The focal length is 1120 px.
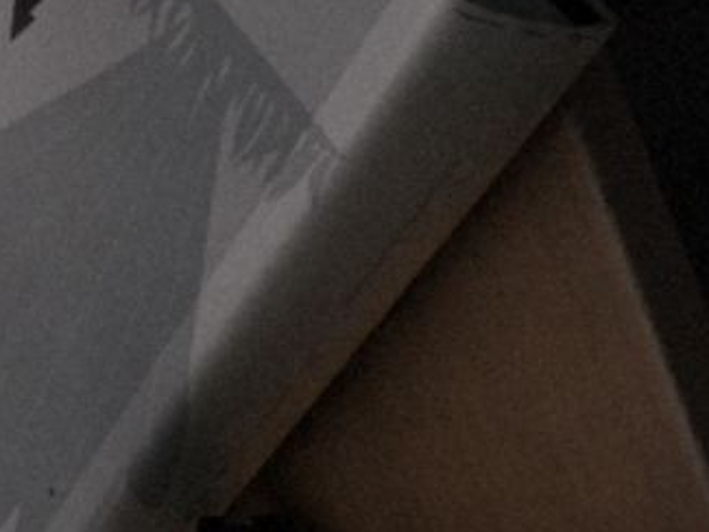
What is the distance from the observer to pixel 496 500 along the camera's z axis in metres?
0.172

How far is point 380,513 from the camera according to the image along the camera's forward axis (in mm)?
188

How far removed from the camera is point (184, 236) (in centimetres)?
15.6

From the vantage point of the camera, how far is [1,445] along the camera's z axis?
7.62 inches

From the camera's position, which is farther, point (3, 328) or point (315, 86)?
point (3, 328)

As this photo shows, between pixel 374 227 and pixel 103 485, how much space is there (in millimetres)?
64

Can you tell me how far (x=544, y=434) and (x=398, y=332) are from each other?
0.098 feet

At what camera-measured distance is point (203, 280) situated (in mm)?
154

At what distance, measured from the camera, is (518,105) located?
0.145 meters

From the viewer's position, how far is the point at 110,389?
0.561ft

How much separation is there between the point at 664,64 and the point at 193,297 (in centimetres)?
21.8

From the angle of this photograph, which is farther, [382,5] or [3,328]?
[3,328]

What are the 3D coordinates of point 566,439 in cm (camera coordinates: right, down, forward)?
(3.0, 2.5, 16.3)

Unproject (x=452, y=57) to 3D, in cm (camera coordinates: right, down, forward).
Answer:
(1.1, -2.4, 12.9)

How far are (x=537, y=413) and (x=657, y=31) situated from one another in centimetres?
19.9

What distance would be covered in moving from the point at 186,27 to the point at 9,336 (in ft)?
0.223

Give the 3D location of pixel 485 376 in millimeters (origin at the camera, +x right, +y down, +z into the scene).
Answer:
(20, 17, 171)

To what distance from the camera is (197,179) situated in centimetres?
15.3

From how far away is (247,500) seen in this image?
21.0 cm

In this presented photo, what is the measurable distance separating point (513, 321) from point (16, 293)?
8.2 centimetres
